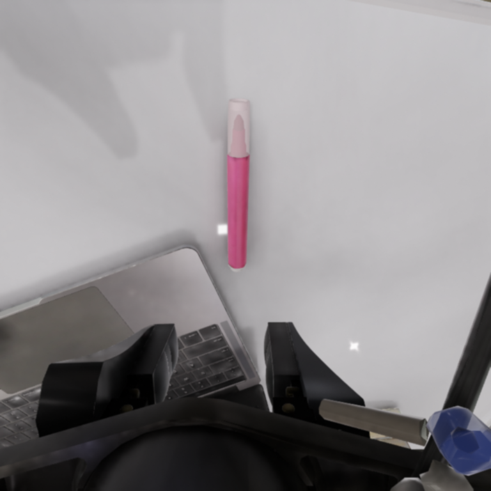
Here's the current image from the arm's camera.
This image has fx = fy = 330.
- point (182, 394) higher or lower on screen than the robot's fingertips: Lower.
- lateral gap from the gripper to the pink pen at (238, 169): Right by 0.007 metres.
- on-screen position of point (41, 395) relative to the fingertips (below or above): Below.
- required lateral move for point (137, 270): Left.
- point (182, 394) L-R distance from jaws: Left by 0.055 metres.
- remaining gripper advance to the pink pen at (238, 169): 0.066 metres.
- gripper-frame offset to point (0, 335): Left by 0.180 metres, down by 0.041 metres and forward by 0.082 metres.
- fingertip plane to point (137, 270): 0.085 metres.
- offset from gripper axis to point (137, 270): Left by 0.069 metres and up by 0.011 metres.
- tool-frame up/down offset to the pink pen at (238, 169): Up by 0.085 metres.
